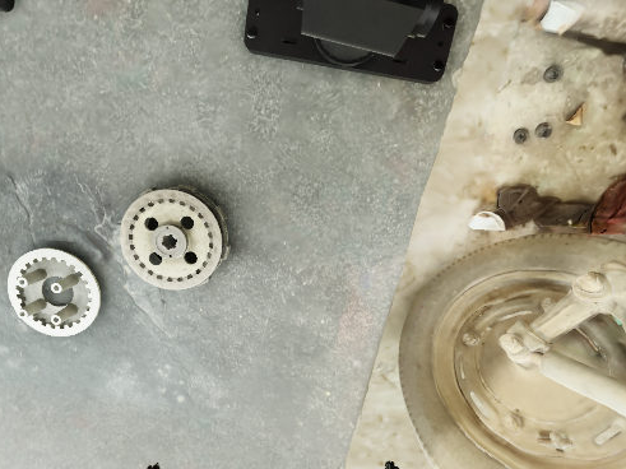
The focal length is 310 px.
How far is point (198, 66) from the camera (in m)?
0.319
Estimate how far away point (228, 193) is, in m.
0.344
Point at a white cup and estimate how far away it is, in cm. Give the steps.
Pixel: (501, 223)
Edges: (469, 219), (511, 219)
Size in the image = 511 - 469 = 42 px
Actual size ≈ 7.8 cm
Distance from the camera = focal length * actual size / size in the image = 310 * 7.8 / 42 = 57.6 cm
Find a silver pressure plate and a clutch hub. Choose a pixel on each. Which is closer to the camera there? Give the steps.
Silver pressure plate: at (78, 317), depth ≈ 37.6 cm
Clutch hub: at (168, 226), depth ≈ 32.1 cm
Comparison: 32.1 < 37.6
Answer: clutch hub
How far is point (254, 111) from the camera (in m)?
0.326
